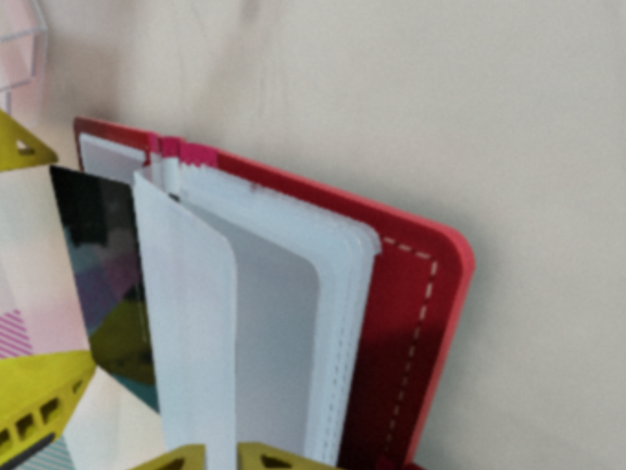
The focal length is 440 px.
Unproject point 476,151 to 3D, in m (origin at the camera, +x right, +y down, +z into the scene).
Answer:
(0.018, -0.009, 0.065)

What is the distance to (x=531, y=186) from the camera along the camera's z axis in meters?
0.06

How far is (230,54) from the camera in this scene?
9.5 cm

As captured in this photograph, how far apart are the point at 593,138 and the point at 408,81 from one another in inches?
0.92

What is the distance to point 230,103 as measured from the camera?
98mm

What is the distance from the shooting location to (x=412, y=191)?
72 mm

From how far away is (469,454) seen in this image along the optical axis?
7.3 centimetres

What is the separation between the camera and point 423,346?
0.07 meters

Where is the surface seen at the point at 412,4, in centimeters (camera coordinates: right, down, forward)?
(1.0, -2.7, 6.8)

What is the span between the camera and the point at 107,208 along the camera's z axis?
12.8 cm

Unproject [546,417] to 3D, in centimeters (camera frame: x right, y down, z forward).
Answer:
(2.9, 2.6, 6.4)

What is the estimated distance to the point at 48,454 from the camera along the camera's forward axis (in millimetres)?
496

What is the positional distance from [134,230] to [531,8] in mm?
99

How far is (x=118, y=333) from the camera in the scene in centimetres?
14.8
